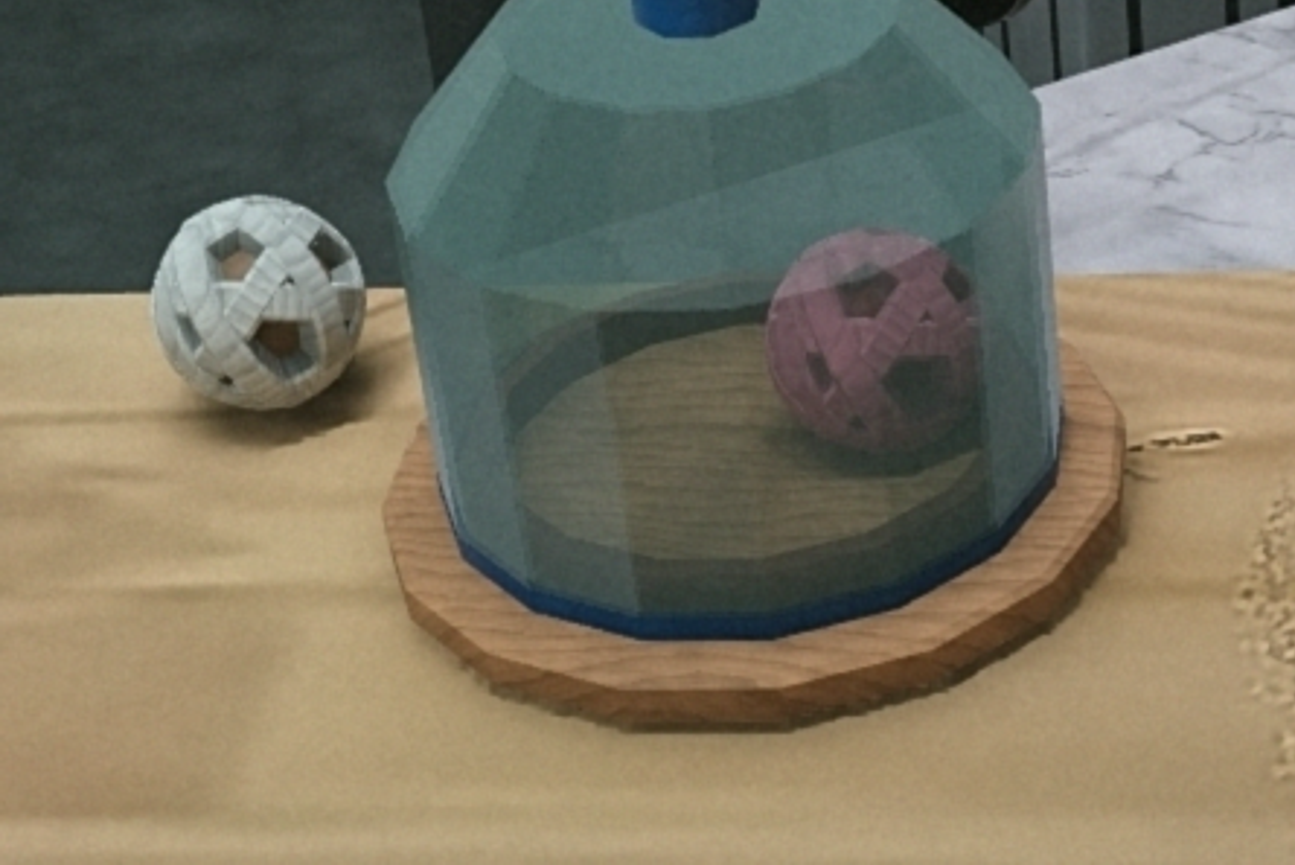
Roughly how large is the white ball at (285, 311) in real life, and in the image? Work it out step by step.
Physical span: about 4.1 cm
Edge pixels: (160, 269), (360, 336)
Apparent span = sqrt((360 - 160)^2 + (336 - 269)^2) = 211 px
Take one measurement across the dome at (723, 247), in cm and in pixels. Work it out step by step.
Physical span: about 11.1 cm
Edge pixels: (402, 272), (1050, 222)
Apparent span = sqrt((1050 - 402)^2 + (272 - 222)^2) = 650 px
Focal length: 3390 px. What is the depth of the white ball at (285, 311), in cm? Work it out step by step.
Depth = focal length * physical span / apparent span = 3390 * 4.1 / 211 = 65.9 cm
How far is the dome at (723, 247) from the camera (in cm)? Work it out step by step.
Depth = focal length * physical span / apparent span = 3390 * 11.1 / 650 = 57.9 cm
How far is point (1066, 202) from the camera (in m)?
1.098
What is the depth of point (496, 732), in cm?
57.9
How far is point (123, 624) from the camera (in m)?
0.615
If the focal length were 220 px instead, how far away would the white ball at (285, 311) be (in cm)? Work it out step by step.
Depth = focal length * physical span / apparent span = 220 * 4.1 / 211 = 4.3 cm
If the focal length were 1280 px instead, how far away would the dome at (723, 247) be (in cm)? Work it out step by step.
Depth = focal length * physical span / apparent span = 1280 * 11.1 / 650 = 21.9 cm
